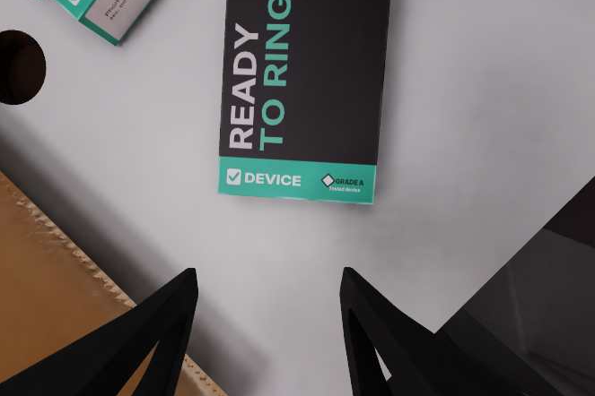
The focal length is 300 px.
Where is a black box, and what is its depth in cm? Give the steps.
Position in the image: (294, 70)
Endpoints: (223, 61), (383, 71)
Size in the image = √((383 − 223)² + (71 − 61)²) = 160 px
Physical size ≈ 10.4 cm
Distance from the camera = focal length × physical size ÷ size in the image = 300 × 10.4 ÷ 160 = 19.5 cm
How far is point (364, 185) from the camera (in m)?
0.192
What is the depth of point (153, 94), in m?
0.243
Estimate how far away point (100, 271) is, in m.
0.209
